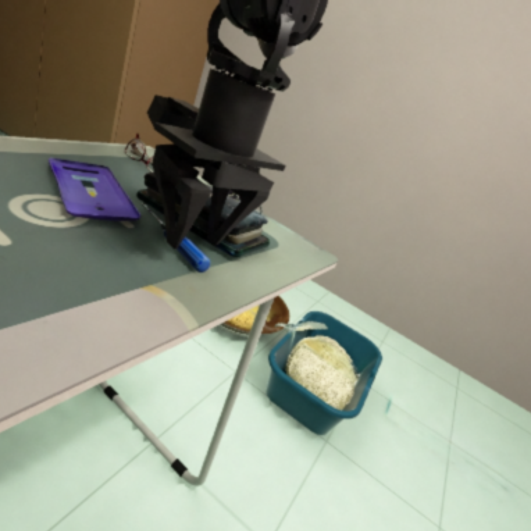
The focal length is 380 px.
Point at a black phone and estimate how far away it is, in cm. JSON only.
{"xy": [248, 245], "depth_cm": 43.2}
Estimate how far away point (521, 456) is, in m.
1.190
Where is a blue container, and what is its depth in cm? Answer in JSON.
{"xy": [314, 360], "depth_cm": 108.7}
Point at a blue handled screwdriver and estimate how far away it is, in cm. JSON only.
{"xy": [186, 252], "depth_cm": 37.3}
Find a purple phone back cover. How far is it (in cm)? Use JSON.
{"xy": [82, 185], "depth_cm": 44.4}
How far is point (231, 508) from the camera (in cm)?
75.0
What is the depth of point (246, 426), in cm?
93.2
